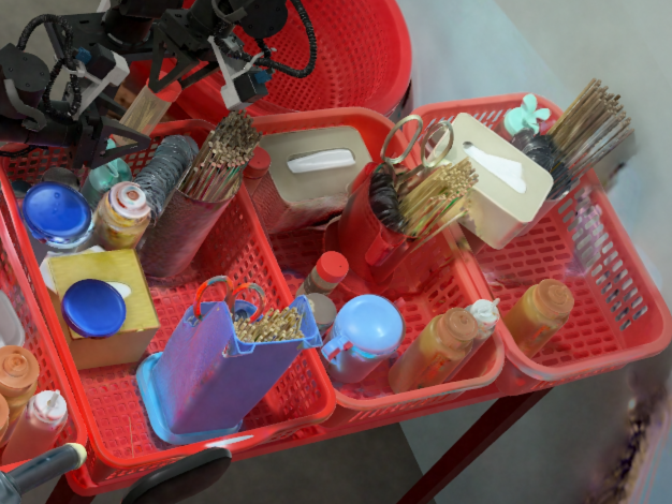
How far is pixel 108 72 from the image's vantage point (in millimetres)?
2017

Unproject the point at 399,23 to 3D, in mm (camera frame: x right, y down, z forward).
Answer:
(107, -385, 2816)

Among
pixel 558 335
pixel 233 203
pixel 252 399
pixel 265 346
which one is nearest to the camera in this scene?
pixel 265 346

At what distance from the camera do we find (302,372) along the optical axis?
2.19 meters

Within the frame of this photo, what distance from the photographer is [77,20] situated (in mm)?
2377

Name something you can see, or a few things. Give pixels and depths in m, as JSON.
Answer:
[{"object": "blue cutlery holder", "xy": [176, 387], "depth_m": 2.104}, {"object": "round red basket", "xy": [395, 87], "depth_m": 2.721}, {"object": "light blue lidded jug", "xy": [352, 356], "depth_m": 2.242}, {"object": "toothpick jar", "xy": [142, 120], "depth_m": 2.075}]

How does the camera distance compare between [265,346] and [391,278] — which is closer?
[265,346]

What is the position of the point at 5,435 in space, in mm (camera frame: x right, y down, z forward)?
(-398, 222, 2022)

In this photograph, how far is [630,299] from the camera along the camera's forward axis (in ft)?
8.29

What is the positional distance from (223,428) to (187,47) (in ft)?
1.64

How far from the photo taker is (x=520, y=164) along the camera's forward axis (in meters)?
2.40

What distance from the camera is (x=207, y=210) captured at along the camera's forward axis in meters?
2.16

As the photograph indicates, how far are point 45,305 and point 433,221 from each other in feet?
1.79

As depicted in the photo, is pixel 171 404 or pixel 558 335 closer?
pixel 171 404

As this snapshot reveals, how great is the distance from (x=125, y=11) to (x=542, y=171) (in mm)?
638

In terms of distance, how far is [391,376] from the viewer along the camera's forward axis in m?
2.33

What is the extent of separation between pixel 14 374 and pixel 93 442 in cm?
13.3

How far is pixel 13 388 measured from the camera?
6.309 feet
